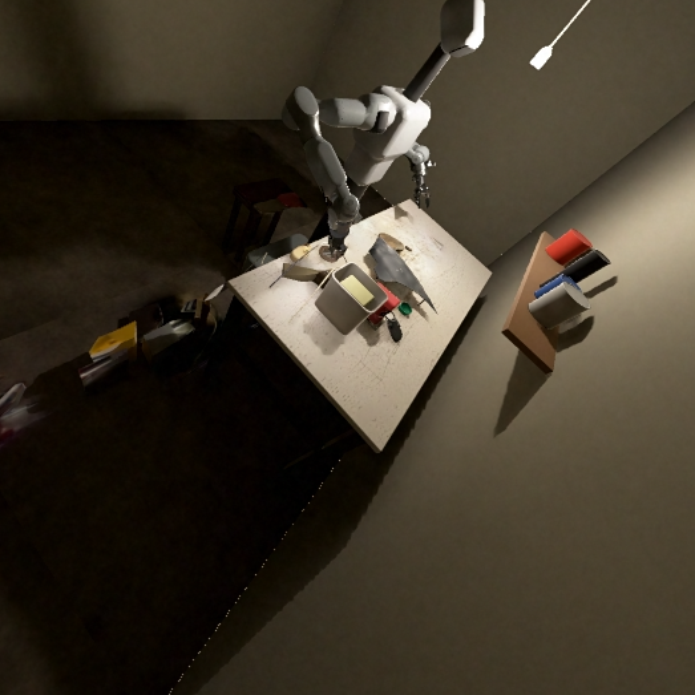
real distance the spot at (409, 433) to the stool @ (262, 196) (inches) = 61.6
camera range to the stool @ (262, 196) (inches) = 68.1
the grey tub @ (340, 300) / the spot at (651, 392) distance (inches) = 29.9
farther item, the grey tub @ (340, 300) vs the dark grey panel @ (386, 262) = dark grey panel
the light grey cylinder @ (544, 312) z-depth (inches) = 40.1
relative depth the spot at (339, 293) wrt the spot at (312, 657) (inches) = 11.6
